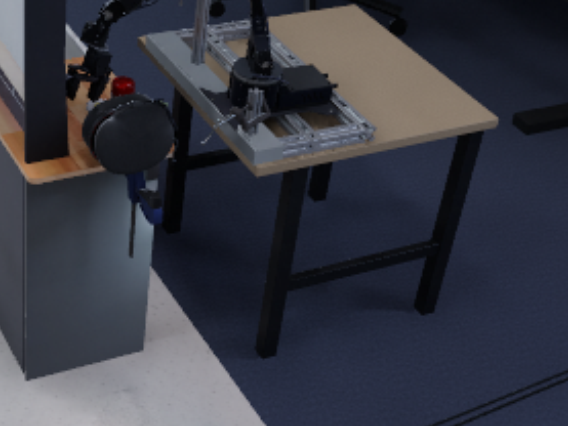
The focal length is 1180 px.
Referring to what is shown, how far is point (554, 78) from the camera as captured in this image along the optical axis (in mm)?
3765

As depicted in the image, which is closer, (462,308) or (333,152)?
(333,152)

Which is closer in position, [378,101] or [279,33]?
[378,101]

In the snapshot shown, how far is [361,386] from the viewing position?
8.199ft

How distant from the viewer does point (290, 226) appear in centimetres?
232.9

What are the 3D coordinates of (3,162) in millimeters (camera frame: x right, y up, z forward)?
(-530, 96, 2194)

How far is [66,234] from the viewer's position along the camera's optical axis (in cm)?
220.4

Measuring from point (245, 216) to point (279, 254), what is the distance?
0.60 metres

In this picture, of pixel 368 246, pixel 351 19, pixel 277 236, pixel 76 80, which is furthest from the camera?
pixel 368 246

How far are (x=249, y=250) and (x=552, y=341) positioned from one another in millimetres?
720

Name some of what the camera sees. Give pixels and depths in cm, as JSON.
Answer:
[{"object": "black round disc", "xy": [117, 125], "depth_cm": 203.5}]

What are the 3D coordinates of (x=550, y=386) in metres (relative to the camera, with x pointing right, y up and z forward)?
(0.564, -0.370, 2.574)

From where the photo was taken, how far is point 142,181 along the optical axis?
212.2cm

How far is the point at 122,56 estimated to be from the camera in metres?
3.55

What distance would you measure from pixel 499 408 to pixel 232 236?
76.6 cm

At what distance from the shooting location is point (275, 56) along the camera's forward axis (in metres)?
2.52

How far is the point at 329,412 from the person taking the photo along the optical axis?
2420 millimetres

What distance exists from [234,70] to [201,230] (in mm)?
716
